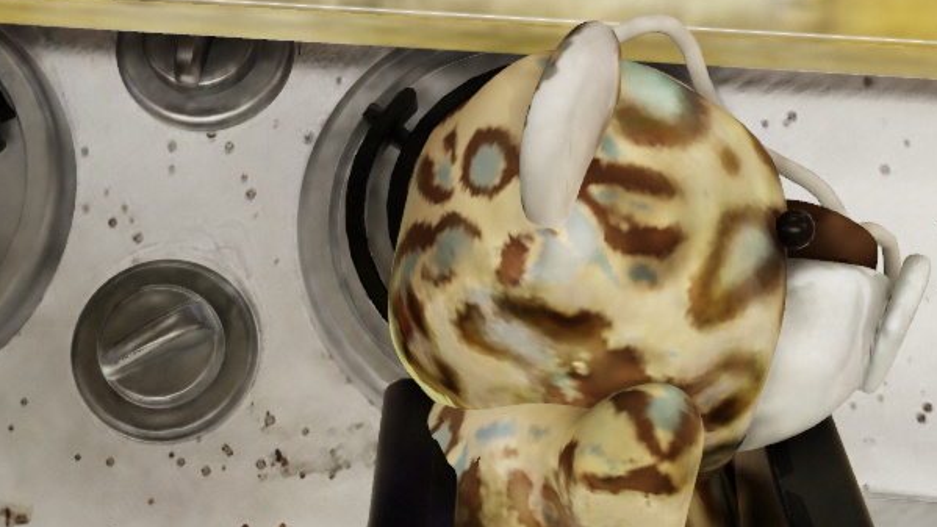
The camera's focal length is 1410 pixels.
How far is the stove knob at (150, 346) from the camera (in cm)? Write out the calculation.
Real size: about 3.6 cm
Opposite edges: (96, 346), (224, 346)
Size in pixels = 224 - 96 = 128 px
Distance = focal length * real size / size in pixels = 1410 * 3.6 / 128 = 39.7 cm
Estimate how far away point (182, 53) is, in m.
0.41
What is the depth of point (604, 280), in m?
0.10
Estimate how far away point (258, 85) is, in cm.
41.8
